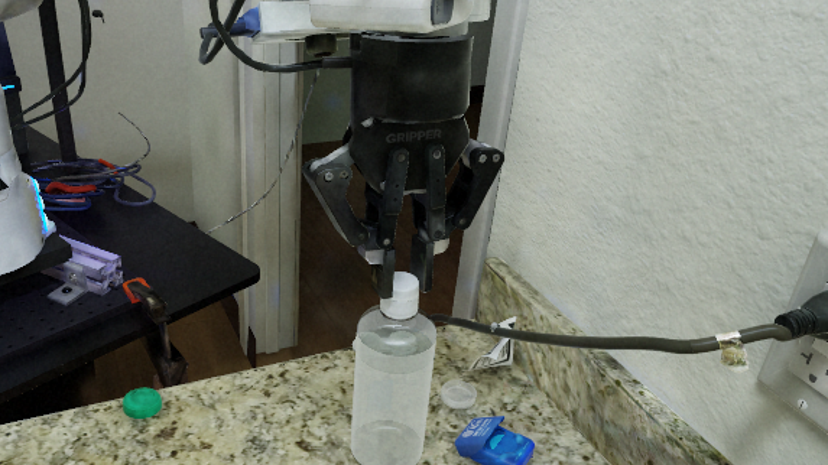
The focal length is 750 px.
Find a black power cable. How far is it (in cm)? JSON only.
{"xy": [811, 318], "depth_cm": 41.3}
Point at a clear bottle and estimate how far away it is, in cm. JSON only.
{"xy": [403, 392], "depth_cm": 52.7}
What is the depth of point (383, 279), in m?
0.498
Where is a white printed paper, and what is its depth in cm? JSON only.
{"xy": [497, 351], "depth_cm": 63.7}
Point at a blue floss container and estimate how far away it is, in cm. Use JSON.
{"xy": [502, 448], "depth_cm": 60.8}
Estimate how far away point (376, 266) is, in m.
0.506
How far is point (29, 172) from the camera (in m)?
1.300
